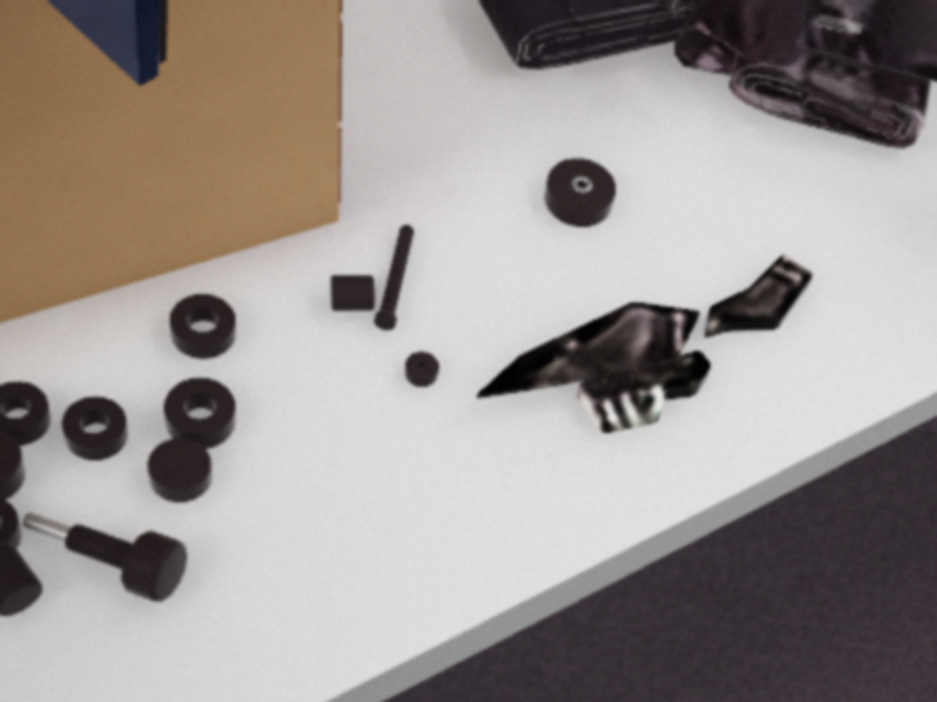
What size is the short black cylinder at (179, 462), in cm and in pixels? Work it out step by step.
Real size: about 2.2 cm
Opposite edges: (179, 437), (179, 502)
Size in the image = 502 - 437 = 65 px
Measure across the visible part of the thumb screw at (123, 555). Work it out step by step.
Real size: about 5.3 cm
Opposite edges: (23, 519), (182, 577)
Size in the image = sqrt((182 - 23)^2 + (577 - 519)^2) = 169 px
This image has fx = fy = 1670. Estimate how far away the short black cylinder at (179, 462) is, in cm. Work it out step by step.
Distance from the camera = focal length * real size / size in the image = 1670 * 2.2 / 65 = 56.5 cm
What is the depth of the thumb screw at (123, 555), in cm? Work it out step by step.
Distance from the camera = focal length * real size / size in the image = 1670 * 5.3 / 169 = 52.4 cm
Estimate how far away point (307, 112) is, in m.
0.562
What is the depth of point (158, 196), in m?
0.557
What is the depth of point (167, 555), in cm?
51.4
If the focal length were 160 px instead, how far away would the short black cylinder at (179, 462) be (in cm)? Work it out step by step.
Distance from the camera = focal length * real size / size in the image = 160 * 2.2 / 65 = 5.4 cm
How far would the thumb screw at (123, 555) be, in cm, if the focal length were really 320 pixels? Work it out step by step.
Distance from the camera = focal length * real size / size in the image = 320 * 5.3 / 169 = 10.0 cm
